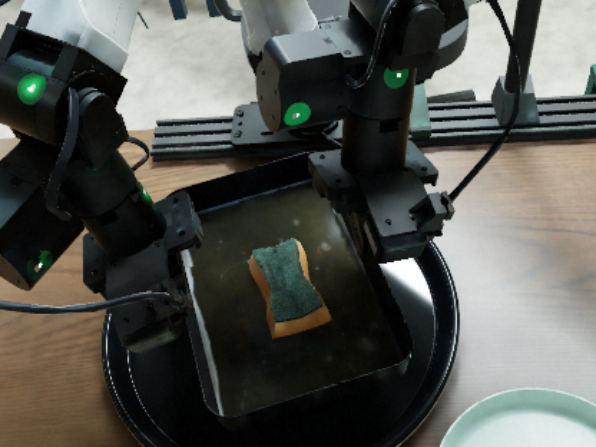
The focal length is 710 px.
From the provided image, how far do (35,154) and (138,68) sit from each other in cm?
180.1

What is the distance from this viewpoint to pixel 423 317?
718 millimetres

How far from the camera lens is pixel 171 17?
2.37 metres

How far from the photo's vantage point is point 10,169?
0.50 meters

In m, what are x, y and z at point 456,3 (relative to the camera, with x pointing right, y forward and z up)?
(0.116, 0.516, 0.161)

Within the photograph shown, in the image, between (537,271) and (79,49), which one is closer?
(79,49)

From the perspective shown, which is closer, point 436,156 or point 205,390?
point 205,390

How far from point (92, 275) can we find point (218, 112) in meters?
1.51

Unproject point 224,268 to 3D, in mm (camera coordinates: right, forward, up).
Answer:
(-74, 716, -46)

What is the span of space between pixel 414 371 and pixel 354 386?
0.334ft

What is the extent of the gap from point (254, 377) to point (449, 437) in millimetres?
177

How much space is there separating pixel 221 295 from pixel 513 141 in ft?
1.33

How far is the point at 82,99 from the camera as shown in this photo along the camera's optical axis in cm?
46.2

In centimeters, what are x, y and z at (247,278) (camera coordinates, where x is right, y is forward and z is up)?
(-5.0, 70.4, -5.5)

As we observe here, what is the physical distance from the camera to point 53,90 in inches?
17.93

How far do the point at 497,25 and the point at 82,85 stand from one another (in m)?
1.92

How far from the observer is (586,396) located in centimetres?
65.1

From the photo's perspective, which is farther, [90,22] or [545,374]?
[545,374]

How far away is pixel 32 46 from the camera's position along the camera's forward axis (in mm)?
490

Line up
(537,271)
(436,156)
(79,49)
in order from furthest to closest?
(436,156) > (537,271) > (79,49)

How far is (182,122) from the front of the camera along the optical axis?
3.016ft

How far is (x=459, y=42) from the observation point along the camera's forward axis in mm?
1406

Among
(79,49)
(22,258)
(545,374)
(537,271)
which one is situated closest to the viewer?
(79,49)
